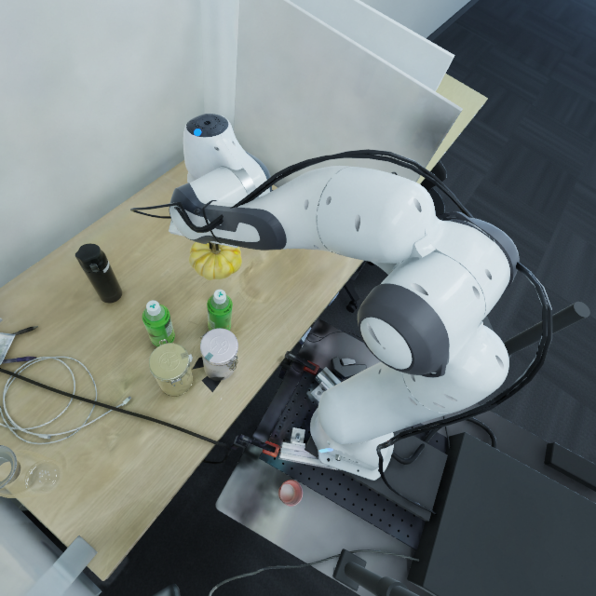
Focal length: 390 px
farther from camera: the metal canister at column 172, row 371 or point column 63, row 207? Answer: Point column 63, row 207.
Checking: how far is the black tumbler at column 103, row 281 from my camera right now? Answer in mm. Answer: ~1019 millimetres.
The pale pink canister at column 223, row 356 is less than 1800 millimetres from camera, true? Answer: Yes.
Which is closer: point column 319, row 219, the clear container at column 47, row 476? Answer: Point column 319, row 219.
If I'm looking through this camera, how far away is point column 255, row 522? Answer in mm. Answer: ~936 millimetres.
